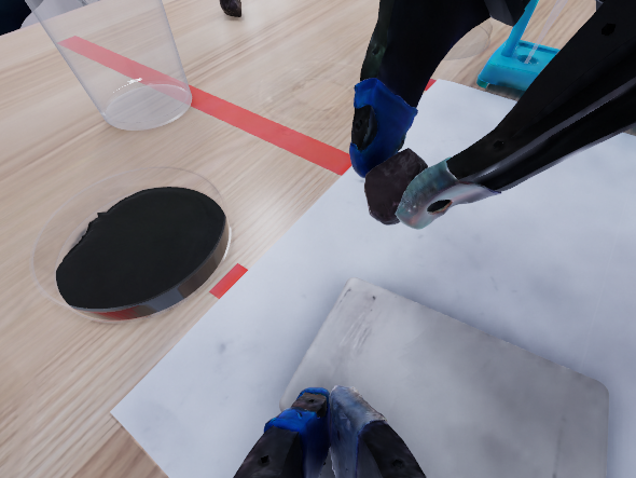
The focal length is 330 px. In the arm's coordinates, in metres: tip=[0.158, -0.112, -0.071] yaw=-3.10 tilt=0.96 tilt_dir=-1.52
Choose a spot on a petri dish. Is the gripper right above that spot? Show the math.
Petri dish: pixel (102, 257)
Where the gripper would land: (327, 391)
Offset right in the image ≈ -0.112 m
Offset up in the image ≈ 0.068 m
Image right, in the arm's axes = (cos(yaw), sin(yaw)) = (cos(-3.10), sin(-3.10)) = (-0.999, -0.042)
Image up, in the arm's axes = (-sin(yaw), cos(yaw)) = (0.042, -0.999)
Move = offset right × image right + offset up × image up = -0.112 × (-0.999, -0.042) + 0.068 × (0.042, -0.999) = (0.115, -0.063) m
Target = tip + move = (0.158, -0.112) + (0.115, -0.063) = (0.273, -0.175) m
Distance to move = √(0.115² + (-0.063)²) = 0.131 m
Lined up (within 0.02 m)? 0.131 ≥ 0.02, so no
